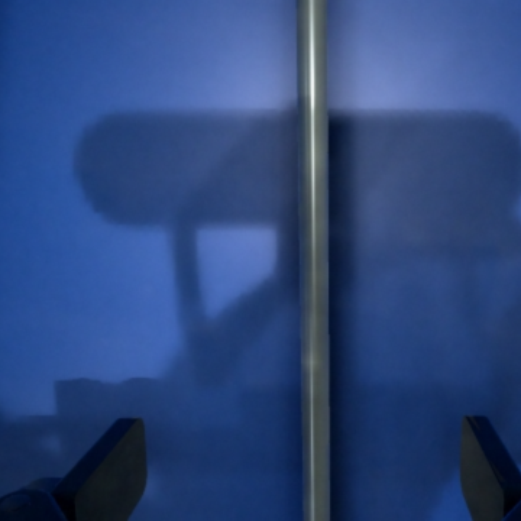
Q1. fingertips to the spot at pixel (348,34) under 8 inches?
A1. Yes

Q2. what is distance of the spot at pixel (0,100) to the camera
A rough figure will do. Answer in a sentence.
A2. It's about 6 inches away.

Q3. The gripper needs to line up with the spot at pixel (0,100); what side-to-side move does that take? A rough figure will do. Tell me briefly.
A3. 3 inches left, more or less.

